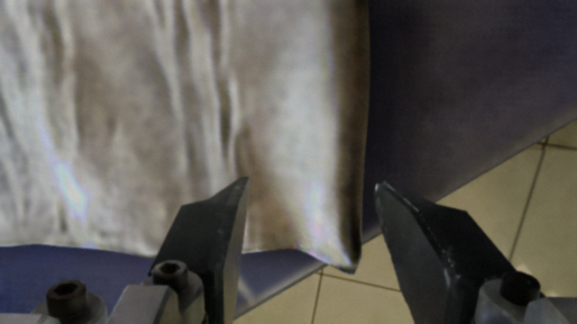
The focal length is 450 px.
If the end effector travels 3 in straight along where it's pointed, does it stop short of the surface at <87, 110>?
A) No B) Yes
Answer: A)
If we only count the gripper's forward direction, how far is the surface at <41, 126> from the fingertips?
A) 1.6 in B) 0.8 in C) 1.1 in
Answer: A)
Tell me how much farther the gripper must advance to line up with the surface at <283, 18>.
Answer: 0.8 in
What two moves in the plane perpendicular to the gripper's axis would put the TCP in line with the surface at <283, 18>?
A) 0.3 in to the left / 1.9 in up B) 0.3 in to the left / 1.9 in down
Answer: A)
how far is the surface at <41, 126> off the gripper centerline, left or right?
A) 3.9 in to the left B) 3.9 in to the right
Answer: A)
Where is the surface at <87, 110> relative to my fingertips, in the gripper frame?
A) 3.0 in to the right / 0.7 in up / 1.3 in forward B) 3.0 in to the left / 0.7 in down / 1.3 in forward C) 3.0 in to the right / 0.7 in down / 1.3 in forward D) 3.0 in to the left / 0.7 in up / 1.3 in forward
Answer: D)
